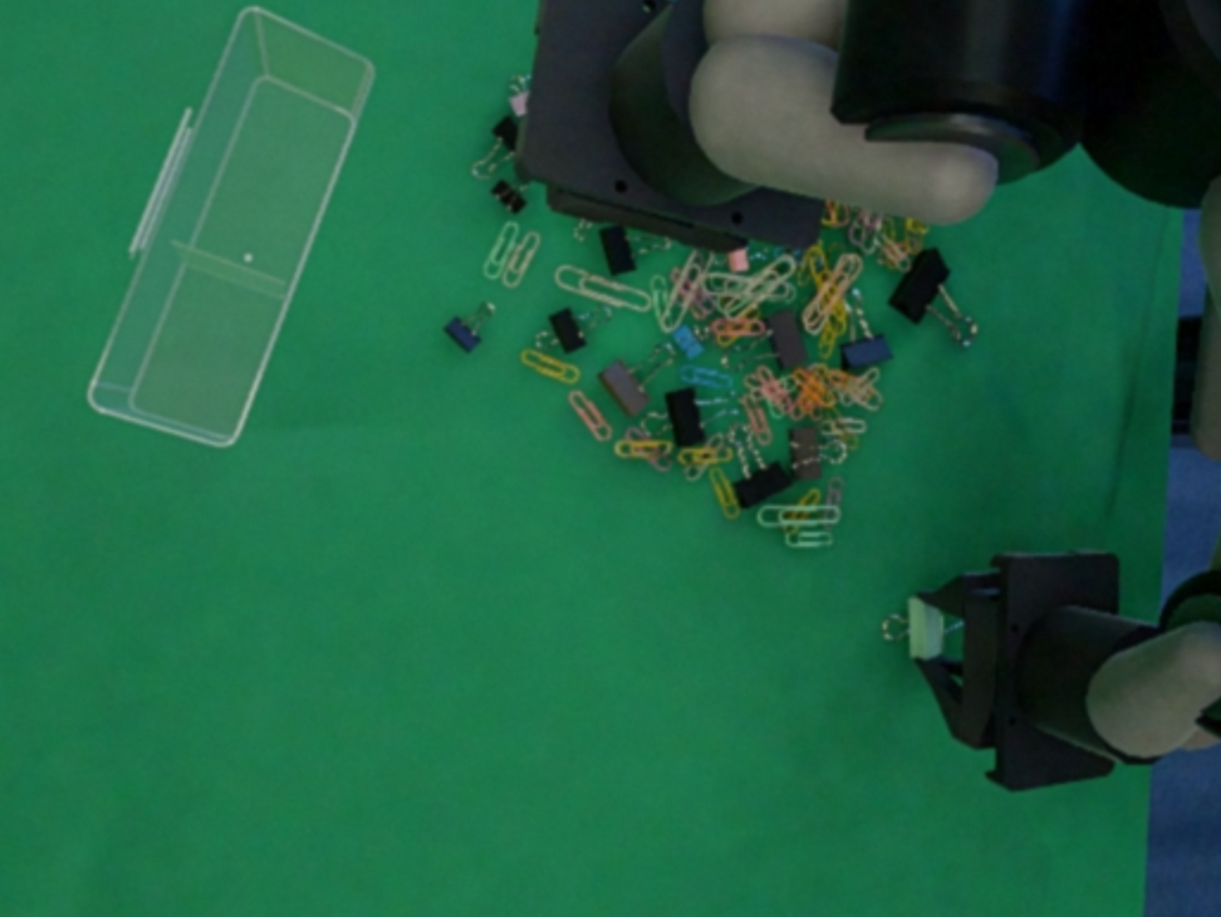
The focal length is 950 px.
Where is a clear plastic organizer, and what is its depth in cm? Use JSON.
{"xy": [248, 238], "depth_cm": 38.2}
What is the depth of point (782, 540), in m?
0.487
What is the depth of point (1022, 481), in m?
0.553
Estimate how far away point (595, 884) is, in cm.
44.8
